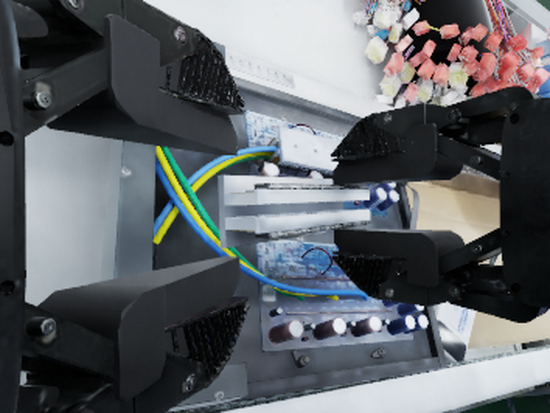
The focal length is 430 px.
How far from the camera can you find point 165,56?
0.14m

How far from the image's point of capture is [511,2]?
116.6 cm

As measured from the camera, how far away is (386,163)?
226 millimetres

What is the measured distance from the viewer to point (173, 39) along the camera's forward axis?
0.14 metres

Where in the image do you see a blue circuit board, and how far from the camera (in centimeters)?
(277, 329), 33.8 centimeters

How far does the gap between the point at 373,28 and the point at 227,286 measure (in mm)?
521

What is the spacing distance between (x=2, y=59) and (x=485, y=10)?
2.355 feet

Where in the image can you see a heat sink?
[260,197]

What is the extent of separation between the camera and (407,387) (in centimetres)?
37.9

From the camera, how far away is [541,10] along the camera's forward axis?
119.2 centimetres

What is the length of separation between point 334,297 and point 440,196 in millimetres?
419

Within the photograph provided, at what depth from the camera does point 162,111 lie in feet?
0.46

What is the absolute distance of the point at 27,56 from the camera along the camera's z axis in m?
0.13

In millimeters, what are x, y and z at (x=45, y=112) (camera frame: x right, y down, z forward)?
(-45, -20, 105)

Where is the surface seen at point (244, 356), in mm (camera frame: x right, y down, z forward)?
(-15, 112, 334)
